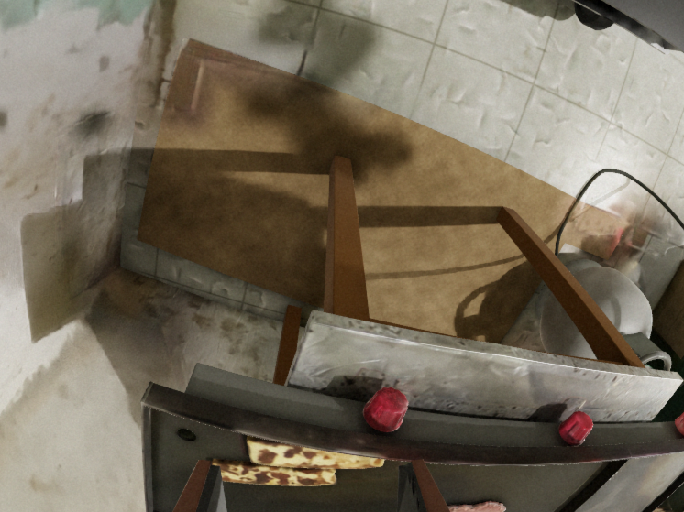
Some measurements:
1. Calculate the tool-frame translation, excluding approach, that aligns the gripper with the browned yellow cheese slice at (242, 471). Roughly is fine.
7 cm to the left, 21 cm down.
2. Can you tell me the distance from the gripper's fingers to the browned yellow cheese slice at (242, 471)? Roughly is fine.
32 cm.
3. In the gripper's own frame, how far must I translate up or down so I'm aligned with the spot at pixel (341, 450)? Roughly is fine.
15 cm down.
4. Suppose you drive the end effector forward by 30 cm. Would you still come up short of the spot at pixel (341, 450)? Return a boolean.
False
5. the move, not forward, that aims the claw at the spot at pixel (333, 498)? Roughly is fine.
3 cm to the right, 27 cm down.
